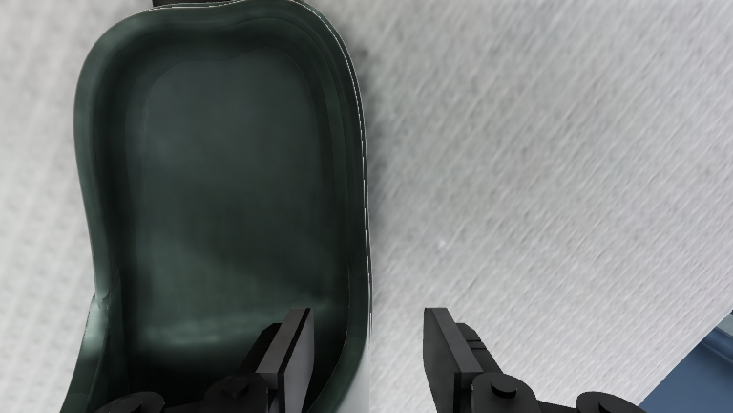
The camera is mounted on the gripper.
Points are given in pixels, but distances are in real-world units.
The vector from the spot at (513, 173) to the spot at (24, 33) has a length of 189 mm.
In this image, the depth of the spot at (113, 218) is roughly 109 mm.
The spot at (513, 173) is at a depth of 157 mm.
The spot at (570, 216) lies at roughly 171 mm from the camera.
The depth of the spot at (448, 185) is 153 mm.
